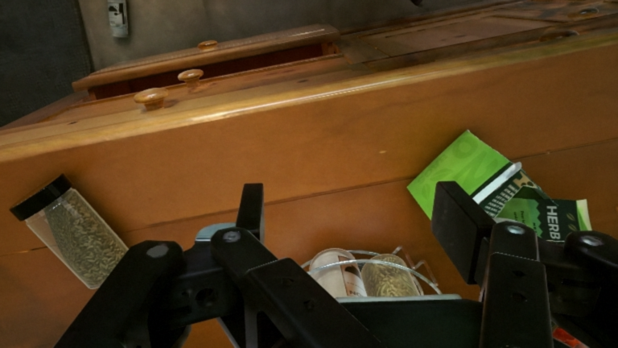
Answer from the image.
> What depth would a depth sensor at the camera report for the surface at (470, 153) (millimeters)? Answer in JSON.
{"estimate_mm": 324}
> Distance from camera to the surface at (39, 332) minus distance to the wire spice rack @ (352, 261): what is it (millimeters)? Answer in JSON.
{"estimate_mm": 70}
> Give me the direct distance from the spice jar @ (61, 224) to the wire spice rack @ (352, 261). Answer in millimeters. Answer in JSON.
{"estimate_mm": 222}
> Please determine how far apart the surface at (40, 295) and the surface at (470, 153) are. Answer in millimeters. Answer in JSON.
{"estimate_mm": 393}
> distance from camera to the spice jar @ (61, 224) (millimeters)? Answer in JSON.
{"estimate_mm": 323}
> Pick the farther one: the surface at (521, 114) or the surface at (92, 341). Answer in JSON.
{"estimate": "surface at (521, 114)"}
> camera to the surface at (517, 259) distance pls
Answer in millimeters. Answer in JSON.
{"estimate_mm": 101}
